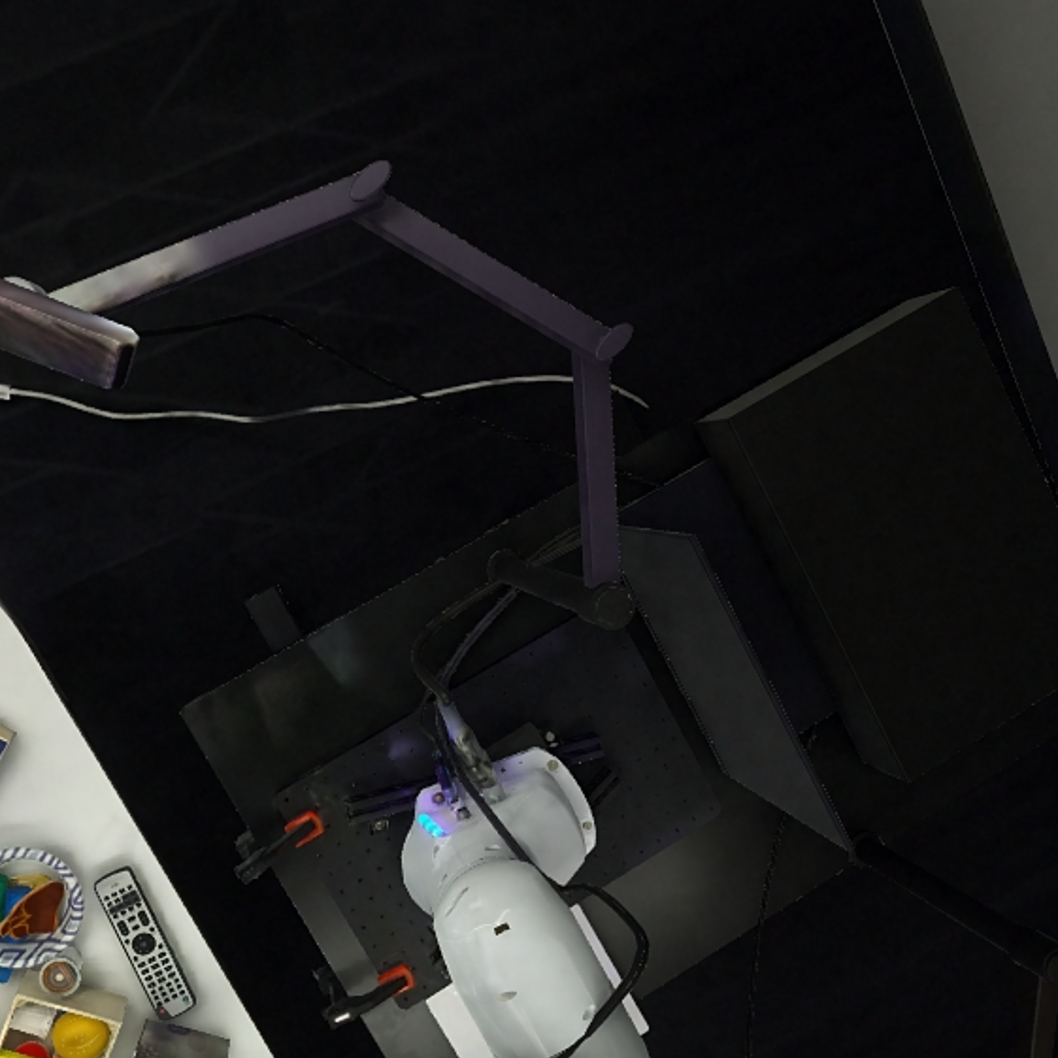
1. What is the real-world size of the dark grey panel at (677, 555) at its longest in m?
Approx. 0.421 m
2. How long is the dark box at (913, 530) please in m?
Approx. 0.494 m
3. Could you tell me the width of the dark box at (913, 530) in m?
Approx. 0.327 m
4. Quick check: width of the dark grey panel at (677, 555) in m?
Approx. 0.169 m
